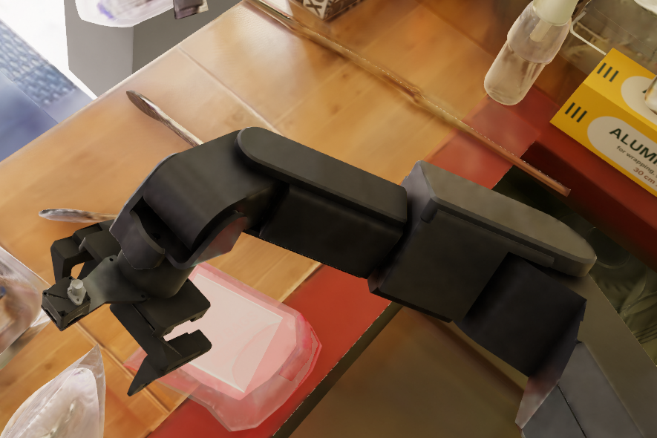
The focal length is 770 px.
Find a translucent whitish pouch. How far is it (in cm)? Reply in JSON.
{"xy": [45, 433], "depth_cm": 64.3}
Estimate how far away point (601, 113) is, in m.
1.167
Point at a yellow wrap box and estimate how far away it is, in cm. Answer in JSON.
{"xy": [612, 85], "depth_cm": 115.9}
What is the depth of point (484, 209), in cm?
62.2
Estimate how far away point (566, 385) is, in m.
0.508
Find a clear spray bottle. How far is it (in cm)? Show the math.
Position in the image: (529, 28)
Endpoints: (523, 10), (565, 38)
Apparent size = √((565 - 523)² + (38 - 10)²) = 50 px
Actual size ≈ 7.3 cm
Distance from the camera = focal length × actual size / apparent size = 770 × 7.3 / 50 = 112.4 cm
